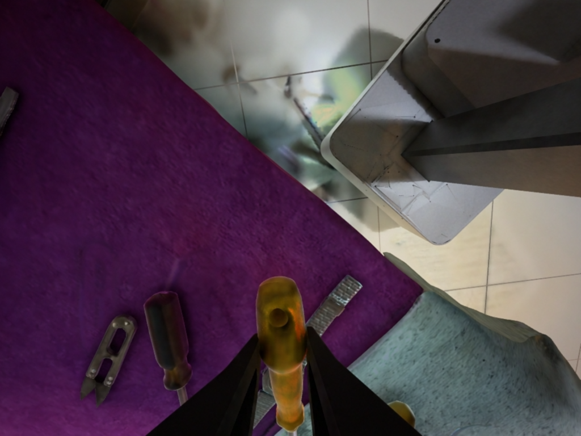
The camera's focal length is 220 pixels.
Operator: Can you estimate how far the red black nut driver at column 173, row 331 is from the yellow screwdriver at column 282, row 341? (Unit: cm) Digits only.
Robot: 10.2
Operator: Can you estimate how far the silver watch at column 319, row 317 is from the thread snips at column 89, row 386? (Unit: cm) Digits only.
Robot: 20.0
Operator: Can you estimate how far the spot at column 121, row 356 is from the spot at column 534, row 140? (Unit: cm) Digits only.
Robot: 51.8
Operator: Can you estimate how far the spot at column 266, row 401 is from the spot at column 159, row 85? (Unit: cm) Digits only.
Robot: 24.9
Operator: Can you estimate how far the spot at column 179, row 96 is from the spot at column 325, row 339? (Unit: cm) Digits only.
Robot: 20.4
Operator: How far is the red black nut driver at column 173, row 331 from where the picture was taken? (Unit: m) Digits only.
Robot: 0.157
